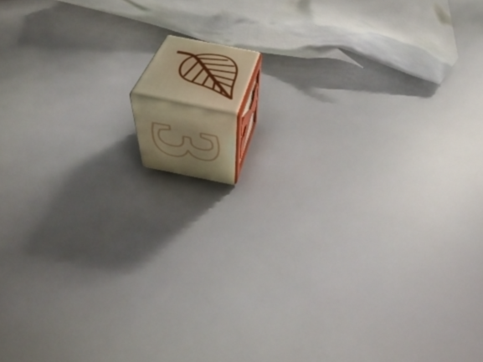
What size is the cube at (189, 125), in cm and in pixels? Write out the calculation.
True size ≈ 4.1 cm
Endpoints: (180, 173), (206, 41)
Size in pixels = √((206 − 180)² + (173 − 41)²) = 135 px
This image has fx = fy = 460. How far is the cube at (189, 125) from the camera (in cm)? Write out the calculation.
Depth = focal length × true size ÷ size in pixels = 460 × 4.1 ÷ 135 = 14.0 cm
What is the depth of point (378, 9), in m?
0.218
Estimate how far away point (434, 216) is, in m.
0.145
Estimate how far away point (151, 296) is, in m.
0.119
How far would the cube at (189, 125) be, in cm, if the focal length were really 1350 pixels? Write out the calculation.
Depth = focal length × true size ÷ size in pixels = 1350 × 4.1 ÷ 135 = 41.0 cm
